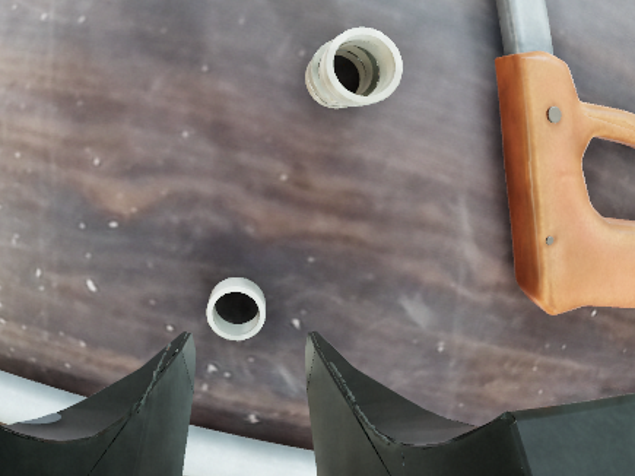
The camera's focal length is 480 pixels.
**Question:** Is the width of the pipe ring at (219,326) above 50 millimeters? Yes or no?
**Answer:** no

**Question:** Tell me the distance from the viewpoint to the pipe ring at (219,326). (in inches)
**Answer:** 6.9 inches

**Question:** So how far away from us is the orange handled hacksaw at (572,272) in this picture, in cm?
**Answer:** 15.5 centimeters

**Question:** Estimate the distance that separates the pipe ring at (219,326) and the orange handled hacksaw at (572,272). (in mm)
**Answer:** 136 millimeters

